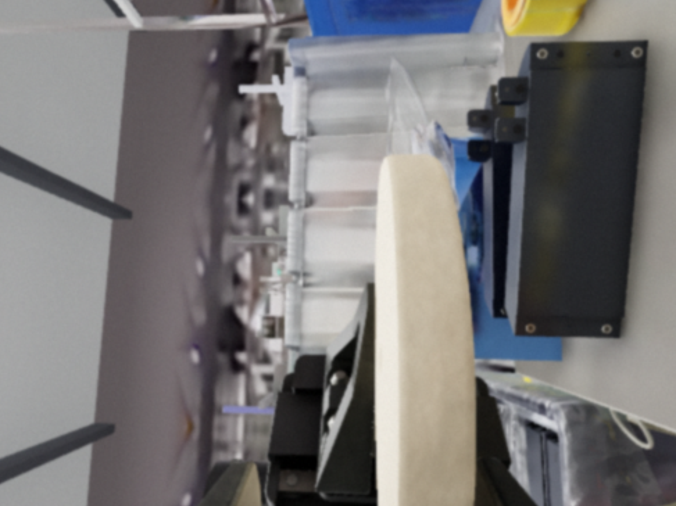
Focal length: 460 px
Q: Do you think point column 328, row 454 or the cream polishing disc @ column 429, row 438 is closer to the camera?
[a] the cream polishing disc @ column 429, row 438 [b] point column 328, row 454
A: [a] the cream polishing disc @ column 429, row 438
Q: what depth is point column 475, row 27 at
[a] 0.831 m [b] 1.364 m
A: [a] 0.831 m
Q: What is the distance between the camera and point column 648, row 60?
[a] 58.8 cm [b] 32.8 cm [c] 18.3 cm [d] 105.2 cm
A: [b] 32.8 cm
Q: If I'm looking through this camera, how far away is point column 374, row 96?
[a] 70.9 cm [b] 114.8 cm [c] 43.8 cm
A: [a] 70.9 cm
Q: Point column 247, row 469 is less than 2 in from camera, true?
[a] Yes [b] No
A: [b] No
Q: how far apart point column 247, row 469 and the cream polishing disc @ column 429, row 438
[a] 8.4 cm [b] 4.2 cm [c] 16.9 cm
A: [b] 4.2 cm
